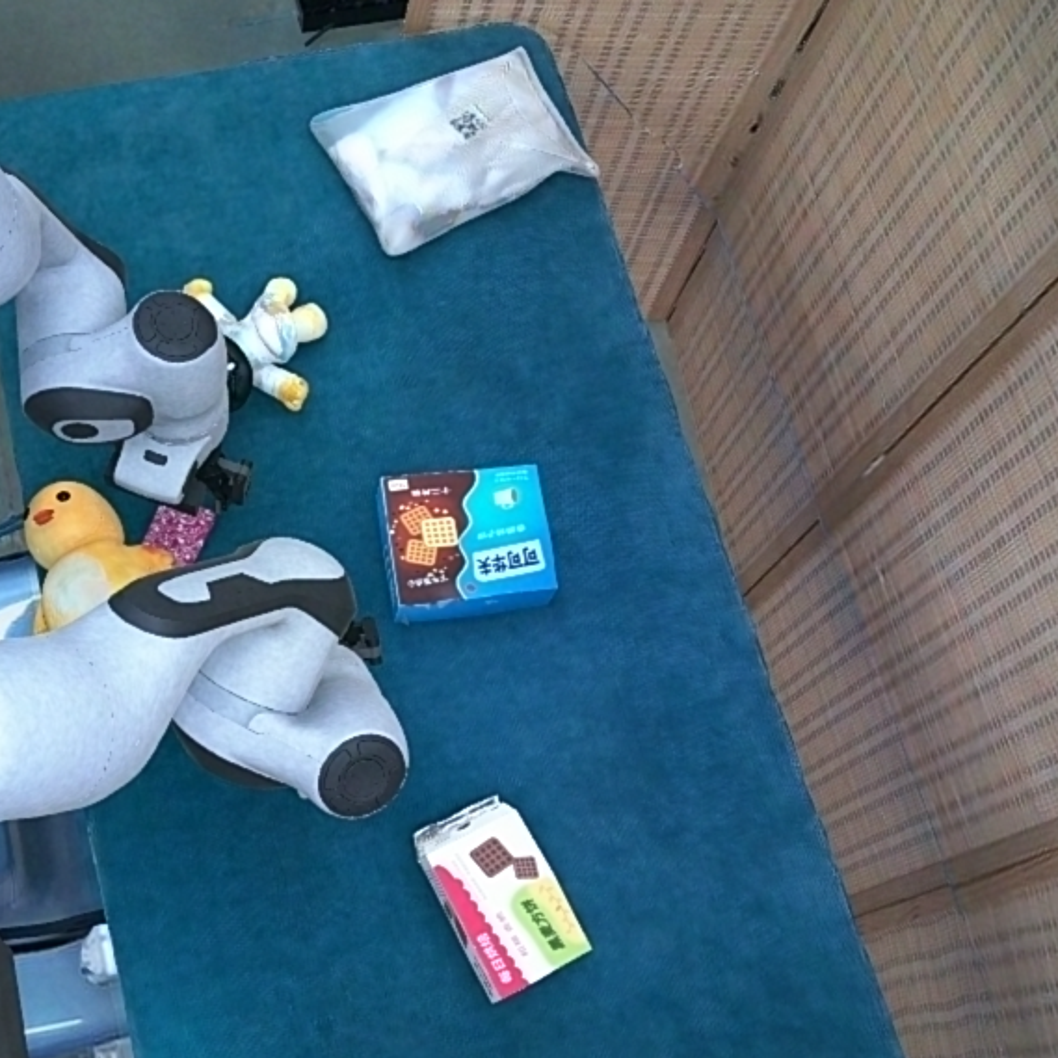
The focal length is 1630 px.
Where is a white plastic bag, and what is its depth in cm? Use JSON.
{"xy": [482, 162], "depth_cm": 184.9}
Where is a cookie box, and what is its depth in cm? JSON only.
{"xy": [506, 549], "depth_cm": 166.9}
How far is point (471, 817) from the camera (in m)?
1.61
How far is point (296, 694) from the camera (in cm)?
120.6
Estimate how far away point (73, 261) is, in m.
1.39
